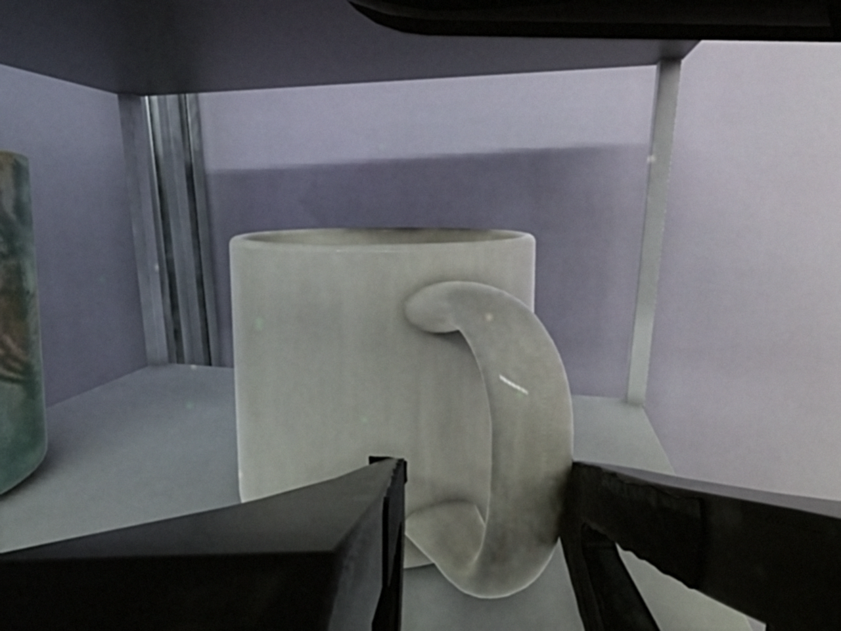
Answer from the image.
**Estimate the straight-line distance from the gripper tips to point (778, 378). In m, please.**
around 0.295 m

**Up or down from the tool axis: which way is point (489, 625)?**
down

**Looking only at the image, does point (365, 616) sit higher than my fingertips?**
no

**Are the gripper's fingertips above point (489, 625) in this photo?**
yes

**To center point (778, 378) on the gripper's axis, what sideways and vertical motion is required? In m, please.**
0.207 m right; 0.035 m down

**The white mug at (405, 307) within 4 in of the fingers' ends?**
yes

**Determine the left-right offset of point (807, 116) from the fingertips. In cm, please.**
20.2 cm right

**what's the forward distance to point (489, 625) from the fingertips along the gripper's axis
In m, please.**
around 0.015 m

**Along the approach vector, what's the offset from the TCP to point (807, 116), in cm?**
around 19.9 cm

